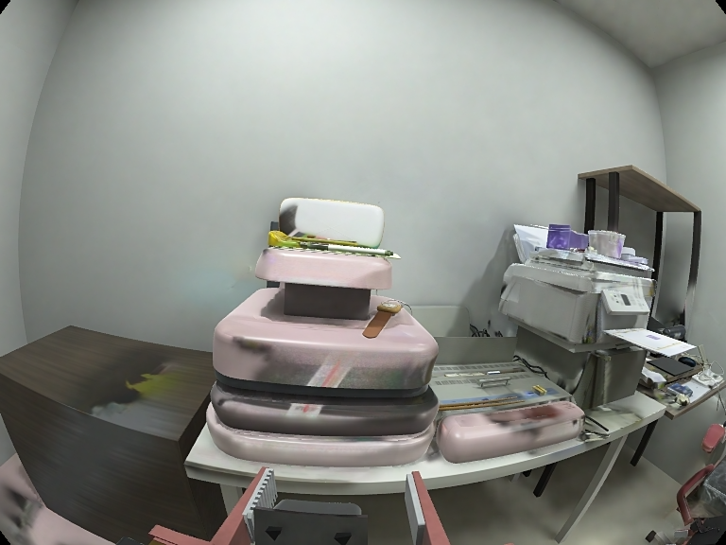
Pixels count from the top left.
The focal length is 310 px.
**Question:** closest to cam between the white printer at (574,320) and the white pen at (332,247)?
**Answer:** white pen

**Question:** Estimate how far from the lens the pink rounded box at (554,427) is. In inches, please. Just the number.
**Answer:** 18.2

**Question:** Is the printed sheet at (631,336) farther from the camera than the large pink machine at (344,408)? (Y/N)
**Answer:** Y

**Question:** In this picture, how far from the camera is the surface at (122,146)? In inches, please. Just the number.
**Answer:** 31.2

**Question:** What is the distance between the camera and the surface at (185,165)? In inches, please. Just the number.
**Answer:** 33.1

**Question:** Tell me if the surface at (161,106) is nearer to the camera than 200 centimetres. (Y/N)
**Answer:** Y

